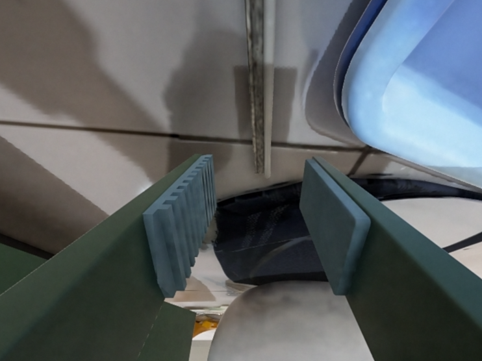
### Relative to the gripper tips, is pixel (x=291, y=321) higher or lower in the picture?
Lower.

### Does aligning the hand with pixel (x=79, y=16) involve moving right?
No.

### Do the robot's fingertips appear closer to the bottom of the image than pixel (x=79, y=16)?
Yes.

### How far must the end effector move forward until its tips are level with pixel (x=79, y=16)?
1.4 cm.

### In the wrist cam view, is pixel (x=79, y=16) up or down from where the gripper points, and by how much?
Up 6.0 cm.

